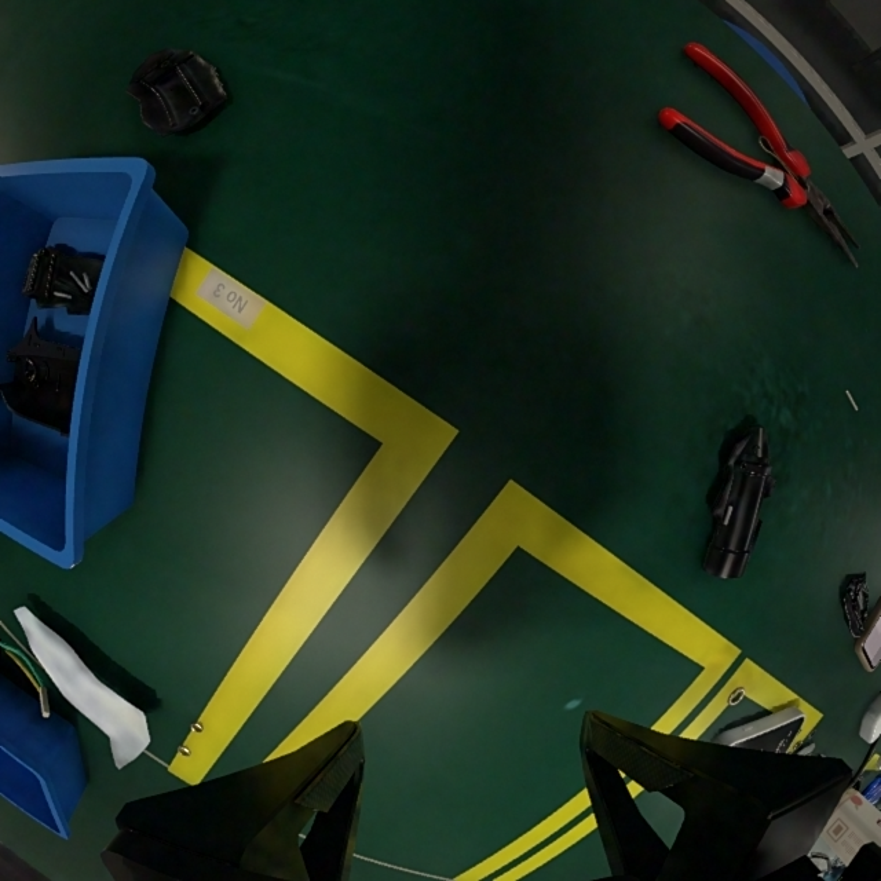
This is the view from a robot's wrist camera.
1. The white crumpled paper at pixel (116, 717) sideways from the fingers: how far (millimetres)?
178 mm to the left
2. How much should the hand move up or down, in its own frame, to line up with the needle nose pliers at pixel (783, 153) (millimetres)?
250 mm up
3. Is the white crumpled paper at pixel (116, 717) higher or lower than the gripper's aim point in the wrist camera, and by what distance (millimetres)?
56 mm down
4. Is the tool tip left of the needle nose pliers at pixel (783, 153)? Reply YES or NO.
YES
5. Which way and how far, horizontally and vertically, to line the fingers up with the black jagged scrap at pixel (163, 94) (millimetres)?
138 mm to the left / 247 mm up
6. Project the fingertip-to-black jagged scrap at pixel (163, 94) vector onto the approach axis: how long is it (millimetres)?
17 mm
